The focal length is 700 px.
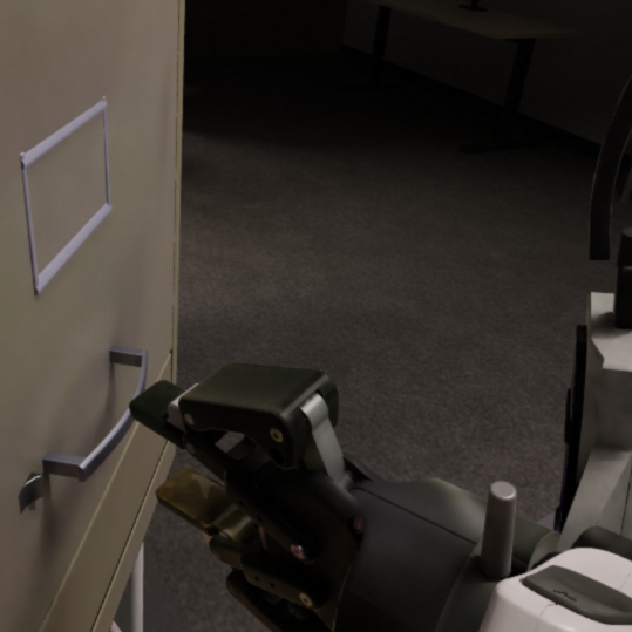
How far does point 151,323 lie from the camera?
47.4 centimetres

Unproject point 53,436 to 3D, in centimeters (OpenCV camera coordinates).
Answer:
(-12.2, 5.5, 32.3)

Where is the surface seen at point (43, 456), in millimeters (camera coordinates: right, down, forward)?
(-123, 63, 315)

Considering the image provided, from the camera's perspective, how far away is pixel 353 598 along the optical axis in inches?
8.62

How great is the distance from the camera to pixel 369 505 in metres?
0.231

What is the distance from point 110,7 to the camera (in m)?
0.303

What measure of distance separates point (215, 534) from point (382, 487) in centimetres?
10.9

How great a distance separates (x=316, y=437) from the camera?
0.234 m

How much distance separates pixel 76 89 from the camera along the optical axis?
28.1 cm

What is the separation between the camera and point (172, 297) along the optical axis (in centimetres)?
52.7

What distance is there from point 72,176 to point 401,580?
205mm

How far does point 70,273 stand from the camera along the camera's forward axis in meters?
0.310

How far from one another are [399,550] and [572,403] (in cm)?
8.3

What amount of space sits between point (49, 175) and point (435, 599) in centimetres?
20.5

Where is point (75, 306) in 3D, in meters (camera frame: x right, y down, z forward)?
(-0.113, -0.005, 0.323)

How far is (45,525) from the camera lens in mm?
332

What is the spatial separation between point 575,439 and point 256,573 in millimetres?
131

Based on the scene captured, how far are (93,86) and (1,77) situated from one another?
83 millimetres
